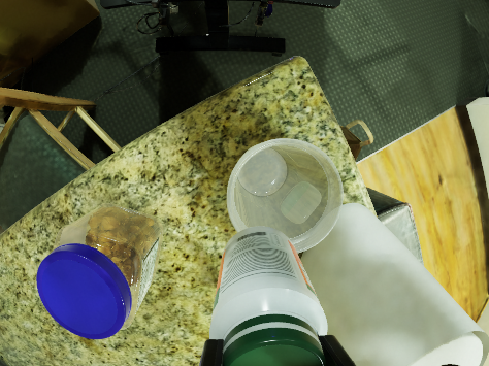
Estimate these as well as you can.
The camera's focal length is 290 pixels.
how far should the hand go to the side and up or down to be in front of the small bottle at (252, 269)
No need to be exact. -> Translate 1 cm left and 3 cm up.
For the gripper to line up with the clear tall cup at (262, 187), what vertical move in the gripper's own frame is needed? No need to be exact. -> Nudge it 10 cm up.
